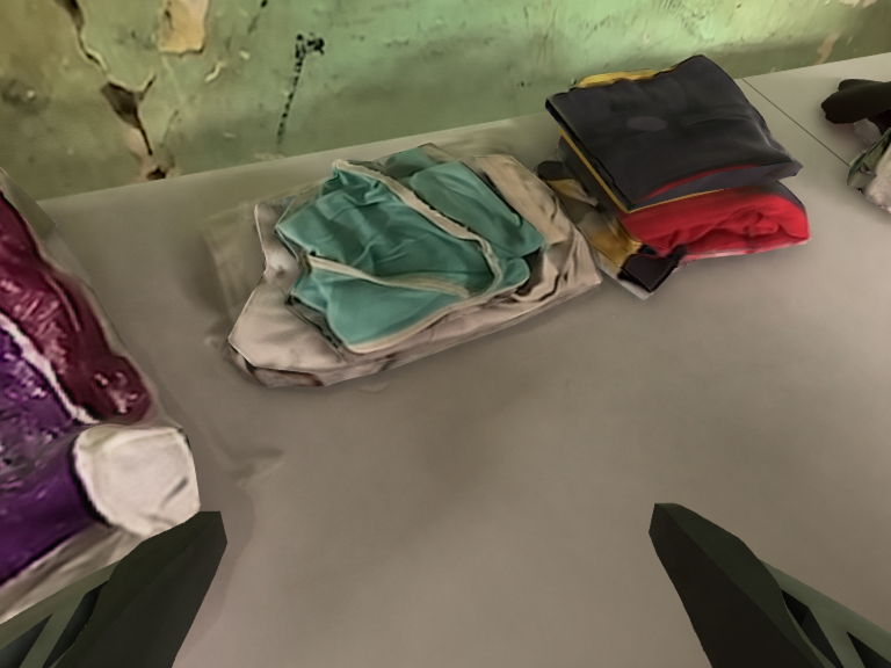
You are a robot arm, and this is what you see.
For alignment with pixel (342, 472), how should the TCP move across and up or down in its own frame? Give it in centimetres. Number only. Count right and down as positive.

(-5.6, 10.9)

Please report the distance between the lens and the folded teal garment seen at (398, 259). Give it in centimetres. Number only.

32.8

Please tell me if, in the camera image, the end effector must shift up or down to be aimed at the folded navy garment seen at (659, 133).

up

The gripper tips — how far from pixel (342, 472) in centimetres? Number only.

20.0

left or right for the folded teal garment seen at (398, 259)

left

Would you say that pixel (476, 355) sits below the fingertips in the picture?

no

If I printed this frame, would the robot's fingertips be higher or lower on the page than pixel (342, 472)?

lower

